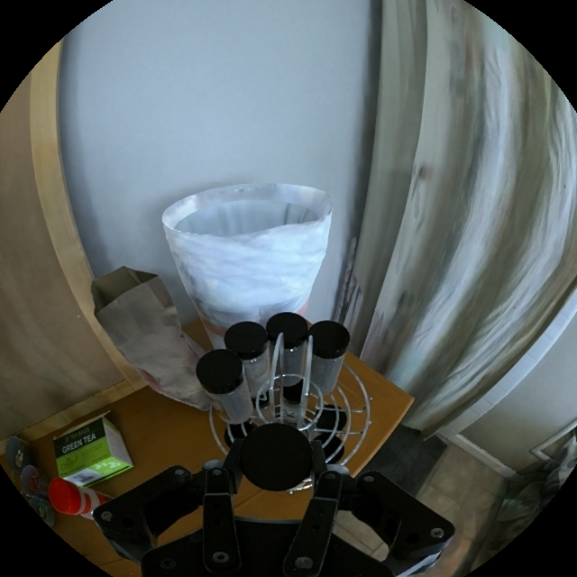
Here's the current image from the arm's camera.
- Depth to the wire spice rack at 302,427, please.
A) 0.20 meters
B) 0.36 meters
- A) 0.20 meters
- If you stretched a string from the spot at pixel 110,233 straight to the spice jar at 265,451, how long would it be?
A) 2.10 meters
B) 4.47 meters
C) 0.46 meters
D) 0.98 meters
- C) 0.46 meters
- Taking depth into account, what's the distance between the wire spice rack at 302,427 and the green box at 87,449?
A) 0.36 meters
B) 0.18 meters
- A) 0.36 meters
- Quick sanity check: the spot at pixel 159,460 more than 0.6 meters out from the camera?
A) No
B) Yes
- A) No
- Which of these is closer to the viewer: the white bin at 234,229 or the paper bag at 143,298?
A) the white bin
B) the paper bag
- B) the paper bag
